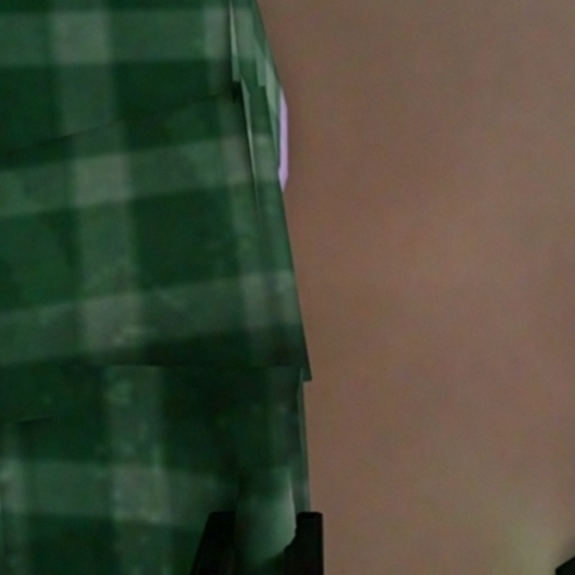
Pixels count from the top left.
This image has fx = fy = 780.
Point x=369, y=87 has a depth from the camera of 325 mm.
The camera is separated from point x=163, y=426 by 182 mm.
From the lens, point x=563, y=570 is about 452 mm away.
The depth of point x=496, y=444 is 405 mm.
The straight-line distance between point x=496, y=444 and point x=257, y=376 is 264 mm.
